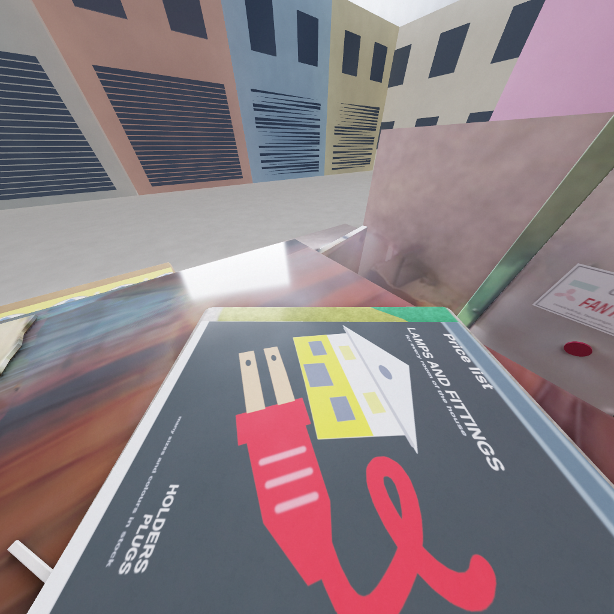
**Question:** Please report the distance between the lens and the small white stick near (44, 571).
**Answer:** 0.071 m

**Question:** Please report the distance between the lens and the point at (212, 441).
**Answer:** 0.090 m

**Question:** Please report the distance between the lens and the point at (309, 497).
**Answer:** 0.076 m

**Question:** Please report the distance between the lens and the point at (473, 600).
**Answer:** 0.058 m

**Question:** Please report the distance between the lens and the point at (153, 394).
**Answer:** 0.125 m

